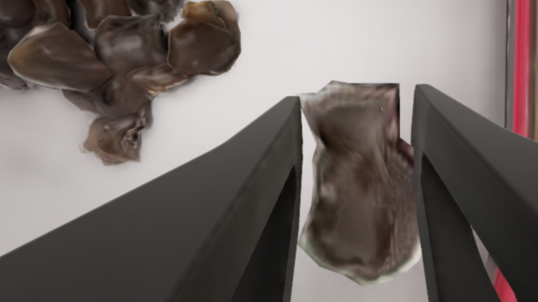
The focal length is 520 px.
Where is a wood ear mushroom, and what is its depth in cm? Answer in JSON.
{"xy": [372, 191], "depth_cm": 10.0}
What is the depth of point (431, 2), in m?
0.272
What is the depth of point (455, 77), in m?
0.271
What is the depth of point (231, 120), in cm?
26.8
